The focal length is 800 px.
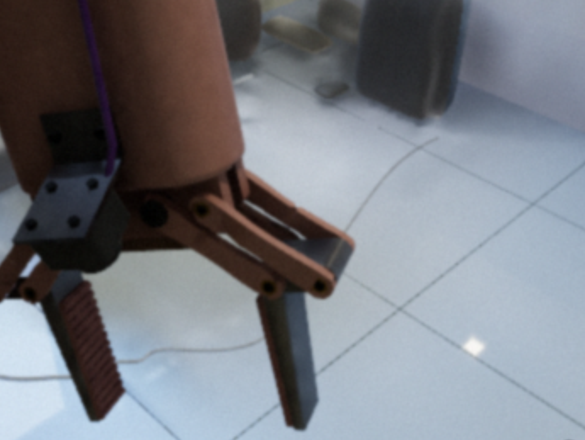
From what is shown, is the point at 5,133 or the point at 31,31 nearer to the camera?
the point at 31,31

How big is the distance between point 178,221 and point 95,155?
3.6 centimetres

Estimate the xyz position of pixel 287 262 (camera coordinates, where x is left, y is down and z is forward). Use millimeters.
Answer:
(2, 14, 269)

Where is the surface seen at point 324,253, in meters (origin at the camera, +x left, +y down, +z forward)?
(-0.011, 0.012, 0.280)

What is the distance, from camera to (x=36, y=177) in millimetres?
280

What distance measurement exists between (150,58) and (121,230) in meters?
0.056

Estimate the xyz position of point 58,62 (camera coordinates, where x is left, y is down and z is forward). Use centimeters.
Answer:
(7.5, -5.1, 25.7)

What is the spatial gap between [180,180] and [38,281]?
0.083 meters

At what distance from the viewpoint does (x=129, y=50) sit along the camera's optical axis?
24.7cm

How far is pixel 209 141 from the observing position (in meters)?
0.261

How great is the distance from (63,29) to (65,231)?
6.4 centimetres

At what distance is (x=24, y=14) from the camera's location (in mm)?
253

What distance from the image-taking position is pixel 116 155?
26.2 centimetres

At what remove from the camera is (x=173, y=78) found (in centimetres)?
25.0

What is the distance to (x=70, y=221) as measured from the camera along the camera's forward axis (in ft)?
0.798

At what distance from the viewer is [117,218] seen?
0.852ft

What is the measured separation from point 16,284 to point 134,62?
119 mm

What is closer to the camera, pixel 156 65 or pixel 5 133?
pixel 156 65

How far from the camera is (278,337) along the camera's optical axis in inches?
11.41

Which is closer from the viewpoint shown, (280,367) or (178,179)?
(178,179)

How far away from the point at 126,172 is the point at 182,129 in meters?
0.027
